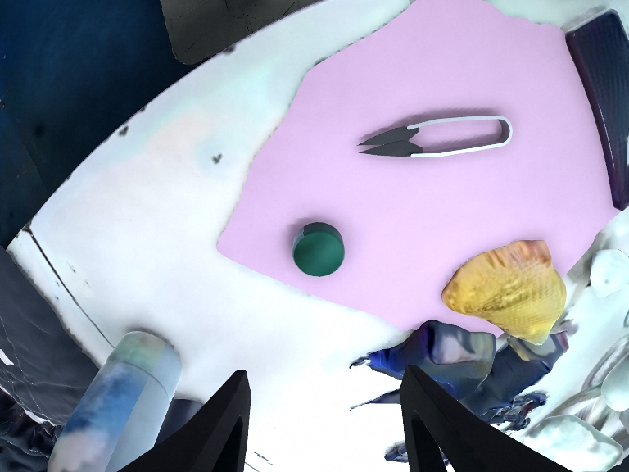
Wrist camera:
(1) Give me the depth of the small thread scissors at pixel column 401, row 145.
Solution: 17.6 centimetres
(2) What's the range from the camera to pixel column 64, row 430?
Solution: 13.5 centimetres
(3) Tell me how far into the scene pixel column 533, row 306 sits, measured from the camera.
Solution: 20.1 centimetres
(4) Verify: pixel column 197, row 17 has smaller depth from the camera than pixel column 438, row 70.
Solution: no
(5) hey which is further back, pixel column 228, row 419 or pixel column 329, row 160
Solution: pixel column 329, row 160
